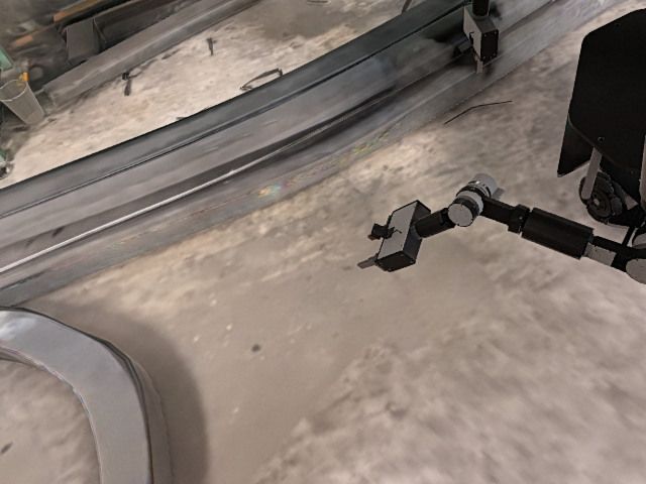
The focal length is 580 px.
What distance separates the plastic cup seen at (13, 95) from the camera?
Answer: About 2.14 m.
Tell me how far it is between the long grey strip seen at (63, 183) and the point at (249, 178).
Answer: About 0.54 m.
Could you check which is nearer to the camera, the point at (249, 178) or the point at (178, 1)?
Answer: The point at (249, 178).
Now find how far the plastic cup seen at (13, 95) is from the point at (291, 111).
Answer: About 1.18 m.
Tell me the distance between the camera and the long grey strip seen at (63, 183).
Answer: About 1.66 m.
Quick one: depth of the point at (65, 195)?
Answer: About 1.64 m.
